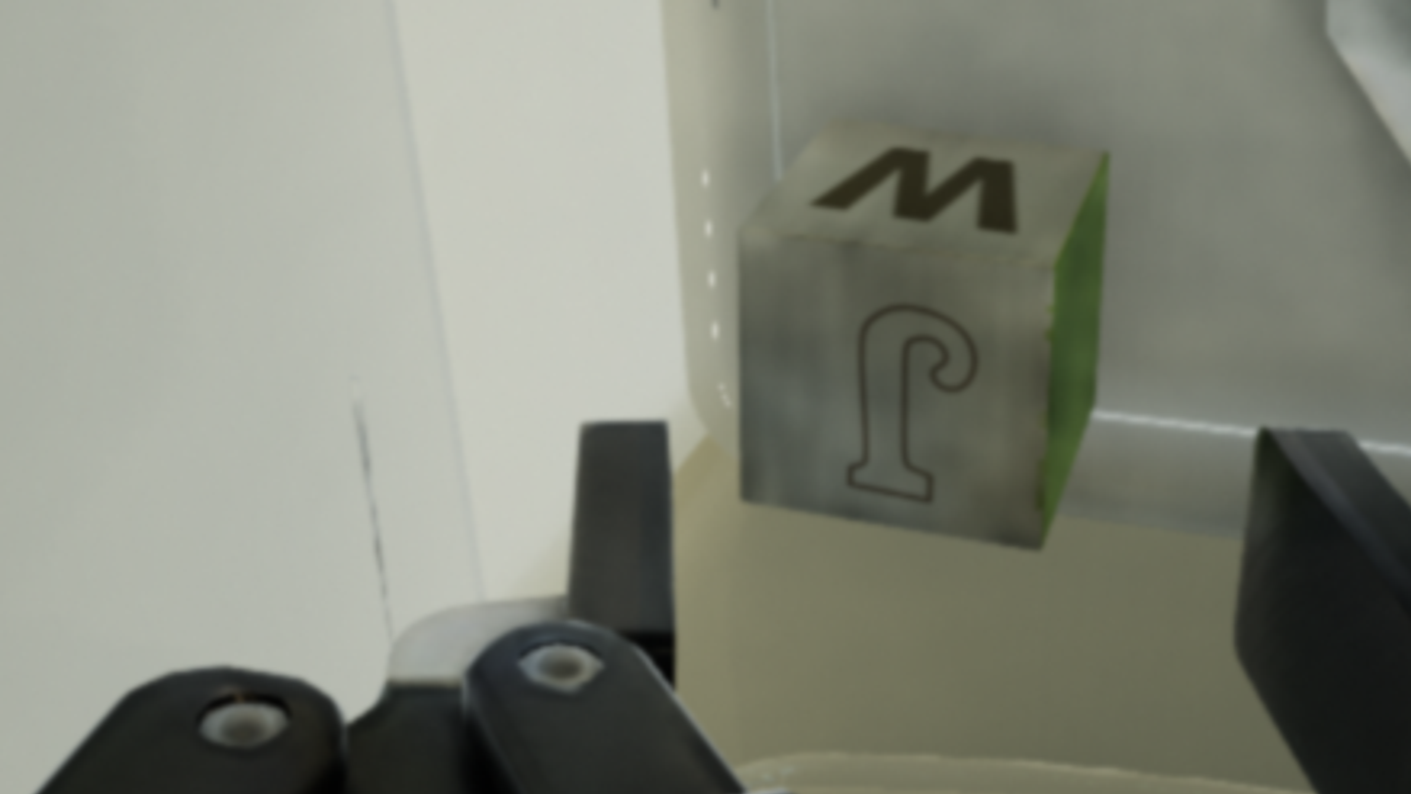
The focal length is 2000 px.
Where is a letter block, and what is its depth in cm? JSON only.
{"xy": [930, 397], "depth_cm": 18.3}
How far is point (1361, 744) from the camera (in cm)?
14.2
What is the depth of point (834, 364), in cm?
18.5
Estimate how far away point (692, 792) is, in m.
0.107
